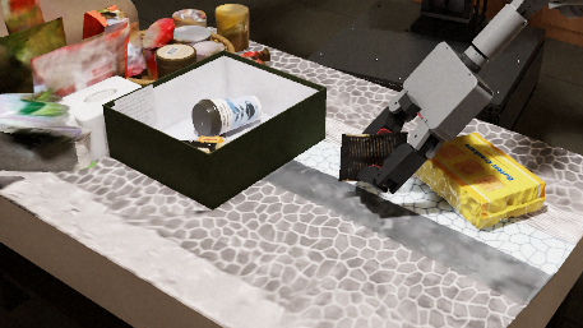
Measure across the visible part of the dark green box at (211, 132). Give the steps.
Actual span ≈ 40.7 cm
Opposite edges: (132, 168), (319, 84)
Apparent span = sqrt((319 - 132)^2 + (168 - 84)^2) = 205 px
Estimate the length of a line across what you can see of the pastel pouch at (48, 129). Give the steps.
Actual span ≈ 15.2 cm
Opposite edges: (48, 96), (48, 172)
Apparent span = 172 - 96 = 76 px
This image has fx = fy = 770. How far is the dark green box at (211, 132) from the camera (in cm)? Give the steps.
Distance = focal length * actual span / apparent span = 770 * 40.7 / 205 = 152.9 cm
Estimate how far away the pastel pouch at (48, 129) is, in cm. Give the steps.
Distance = focal length * actual span / apparent span = 770 * 15.2 / 76 = 154.0 cm
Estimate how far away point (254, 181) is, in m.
1.467
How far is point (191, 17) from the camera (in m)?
1.965
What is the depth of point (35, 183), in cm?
145.8
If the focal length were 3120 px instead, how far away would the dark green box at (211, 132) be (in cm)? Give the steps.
Distance = focal length * actual span / apparent span = 3120 * 40.7 / 205 = 619.4 cm
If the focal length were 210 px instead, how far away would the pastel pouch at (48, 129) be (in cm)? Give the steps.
Distance = focal length * actual span / apparent span = 210 * 15.2 / 76 = 42.0 cm
